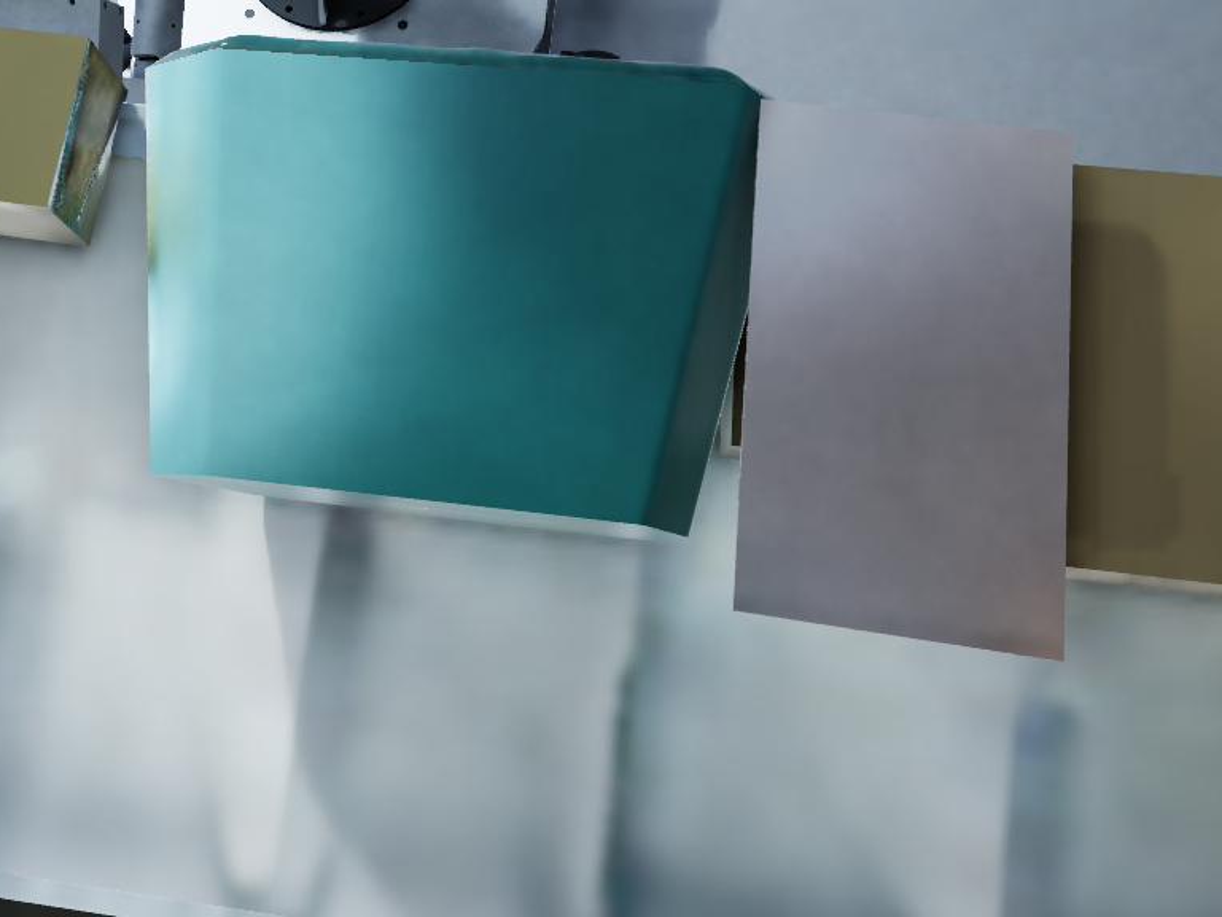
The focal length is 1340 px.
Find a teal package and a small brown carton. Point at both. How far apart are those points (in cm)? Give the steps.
Teal package: pixel (467, 363), depth ≈ 59.6 cm
Small brown carton: pixel (11, 107), depth ≈ 67.0 cm
Difference across the image ≈ 26.1 cm
Depth difference = 67.0 − 59.6 = 7.4 cm
Distance = √(difference across the image² + depth difference²) = √(26.1² + 7.4²) = 27.1 cm
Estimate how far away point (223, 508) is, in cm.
68.9
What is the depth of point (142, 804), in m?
0.670
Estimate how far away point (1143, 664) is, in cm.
63.3
